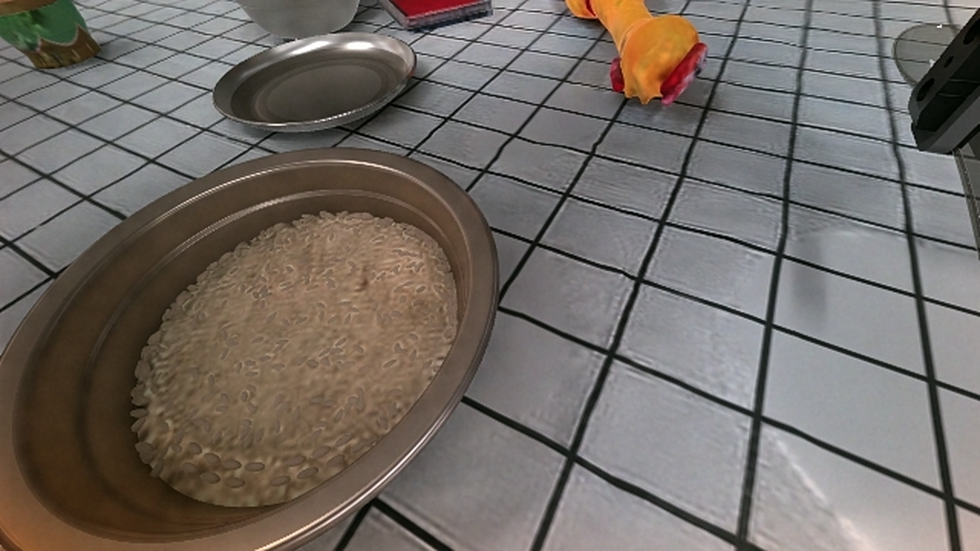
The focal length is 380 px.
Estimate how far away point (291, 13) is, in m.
0.31
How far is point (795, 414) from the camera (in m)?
0.12
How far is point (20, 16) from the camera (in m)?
0.30
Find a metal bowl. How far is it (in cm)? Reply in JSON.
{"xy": [51, 366], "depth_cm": 10.1}
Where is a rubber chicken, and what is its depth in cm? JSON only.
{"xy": [660, 57], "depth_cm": 20.9}
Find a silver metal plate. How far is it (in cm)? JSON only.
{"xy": [372, 77], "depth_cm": 28.5}
